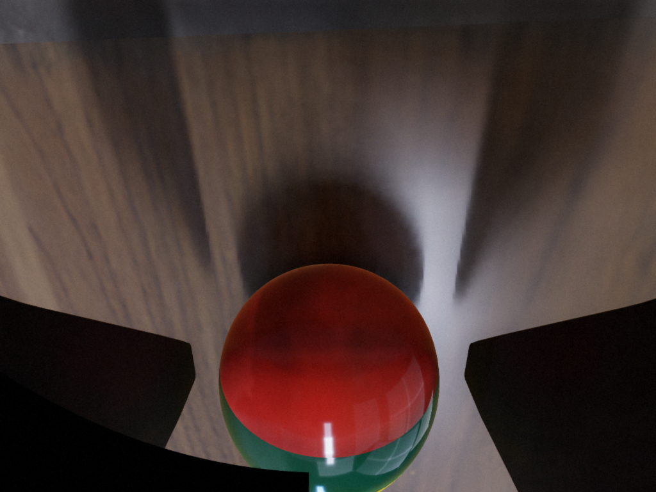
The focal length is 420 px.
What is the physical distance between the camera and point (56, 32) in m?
0.107

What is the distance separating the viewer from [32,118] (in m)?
0.118

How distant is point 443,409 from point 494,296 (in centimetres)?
4.9

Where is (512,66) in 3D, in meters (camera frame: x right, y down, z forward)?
(0.043, -0.042, 0.098)

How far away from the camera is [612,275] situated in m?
0.119

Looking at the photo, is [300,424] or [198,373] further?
[198,373]

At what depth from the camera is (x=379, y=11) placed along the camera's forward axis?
0.097m

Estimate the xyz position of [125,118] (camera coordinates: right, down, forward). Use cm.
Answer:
(-5.5, -3.5, 11.5)

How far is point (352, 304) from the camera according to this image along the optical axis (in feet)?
0.302

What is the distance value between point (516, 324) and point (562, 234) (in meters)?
0.032

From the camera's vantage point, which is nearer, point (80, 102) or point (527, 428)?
point (527, 428)

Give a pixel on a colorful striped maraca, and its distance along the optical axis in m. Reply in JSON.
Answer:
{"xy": [332, 363], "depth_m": 0.084}

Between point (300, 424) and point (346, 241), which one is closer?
point (300, 424)

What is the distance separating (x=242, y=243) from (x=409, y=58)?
0.069 m

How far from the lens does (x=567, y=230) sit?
0.377ft

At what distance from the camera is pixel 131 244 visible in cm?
13.4

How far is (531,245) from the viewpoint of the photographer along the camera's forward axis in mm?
118

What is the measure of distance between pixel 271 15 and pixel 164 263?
3.17 inches
